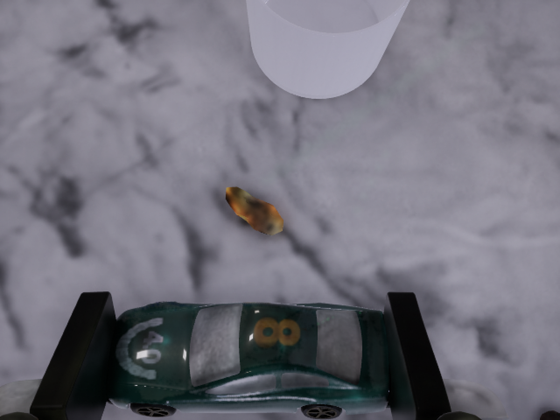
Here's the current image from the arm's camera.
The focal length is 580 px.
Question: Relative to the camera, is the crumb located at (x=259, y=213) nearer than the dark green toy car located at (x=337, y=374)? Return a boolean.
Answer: False

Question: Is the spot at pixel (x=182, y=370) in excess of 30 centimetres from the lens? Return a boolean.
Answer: False

